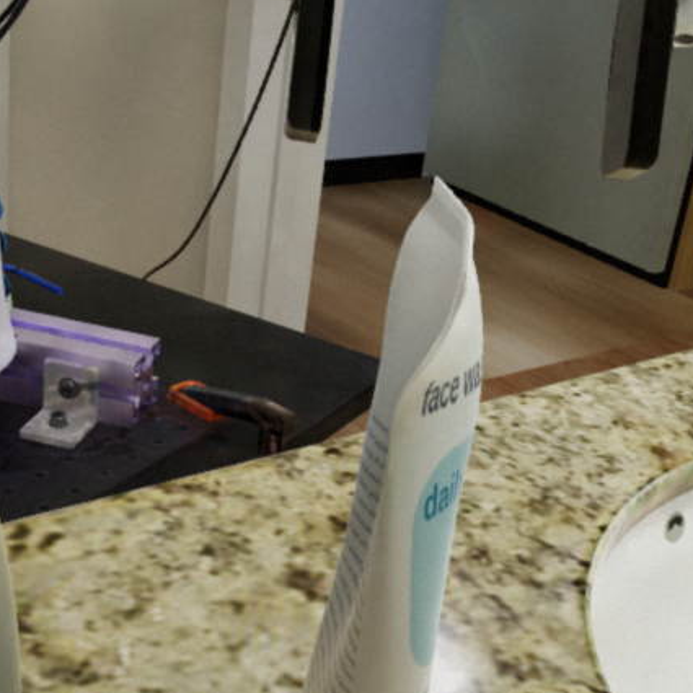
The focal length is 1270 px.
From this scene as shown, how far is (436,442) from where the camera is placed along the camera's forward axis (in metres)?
0.245

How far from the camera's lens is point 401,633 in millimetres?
251

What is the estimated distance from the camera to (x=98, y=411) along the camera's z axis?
2.557 ft

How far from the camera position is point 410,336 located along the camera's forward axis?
27.0 centimetres

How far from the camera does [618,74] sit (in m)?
0.252
